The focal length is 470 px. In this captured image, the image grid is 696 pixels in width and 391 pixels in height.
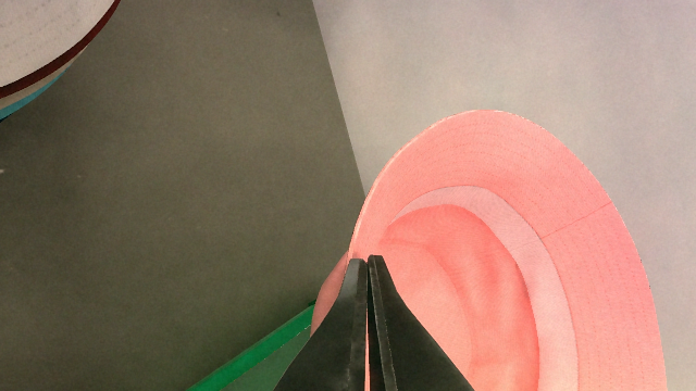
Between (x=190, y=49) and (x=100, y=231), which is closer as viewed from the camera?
(x=100, y=231)

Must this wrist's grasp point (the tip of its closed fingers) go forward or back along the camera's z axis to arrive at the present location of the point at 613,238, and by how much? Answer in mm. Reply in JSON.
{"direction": "forward", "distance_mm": 123}

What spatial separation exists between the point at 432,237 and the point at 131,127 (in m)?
0.28

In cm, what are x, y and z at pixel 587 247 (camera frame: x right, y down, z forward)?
(15.7, 3.4, 30.7)

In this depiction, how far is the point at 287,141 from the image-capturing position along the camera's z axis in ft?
1.84

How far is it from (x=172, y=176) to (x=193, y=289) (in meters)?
0.11

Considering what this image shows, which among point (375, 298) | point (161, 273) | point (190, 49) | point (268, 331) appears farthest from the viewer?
point (190, 49)

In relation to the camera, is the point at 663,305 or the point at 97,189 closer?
the point at 97,189

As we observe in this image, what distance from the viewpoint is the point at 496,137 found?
0.859ft

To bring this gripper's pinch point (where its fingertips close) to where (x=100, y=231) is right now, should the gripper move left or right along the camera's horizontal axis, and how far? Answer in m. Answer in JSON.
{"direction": "left", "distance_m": 0.206}

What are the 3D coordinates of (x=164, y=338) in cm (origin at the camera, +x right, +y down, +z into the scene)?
(-15.3, 11.9, 38.9)

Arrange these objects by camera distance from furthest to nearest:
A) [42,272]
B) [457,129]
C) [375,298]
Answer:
[42,272], [457,129], [375,298]

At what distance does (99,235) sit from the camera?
37.5cm

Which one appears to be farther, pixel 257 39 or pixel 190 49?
pixel 257 39

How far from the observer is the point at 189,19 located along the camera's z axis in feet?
1.66

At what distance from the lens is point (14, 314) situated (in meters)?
0.32

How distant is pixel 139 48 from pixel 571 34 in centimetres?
42.6

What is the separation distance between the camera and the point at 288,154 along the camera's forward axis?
55.5 cm

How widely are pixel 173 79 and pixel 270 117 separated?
12.0cm

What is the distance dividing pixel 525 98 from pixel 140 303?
1.397ft

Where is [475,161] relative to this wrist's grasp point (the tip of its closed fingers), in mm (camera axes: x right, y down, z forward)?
(66, -54, 87)

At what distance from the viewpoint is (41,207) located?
1.151 feet

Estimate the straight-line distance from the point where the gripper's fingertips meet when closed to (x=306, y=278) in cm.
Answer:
35.0

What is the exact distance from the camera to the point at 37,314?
330mm

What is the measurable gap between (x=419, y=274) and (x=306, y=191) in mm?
247

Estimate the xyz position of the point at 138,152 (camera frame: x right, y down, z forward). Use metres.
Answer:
(-0.188, -0.039, 0.419)

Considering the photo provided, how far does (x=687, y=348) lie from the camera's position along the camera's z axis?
0.42 m
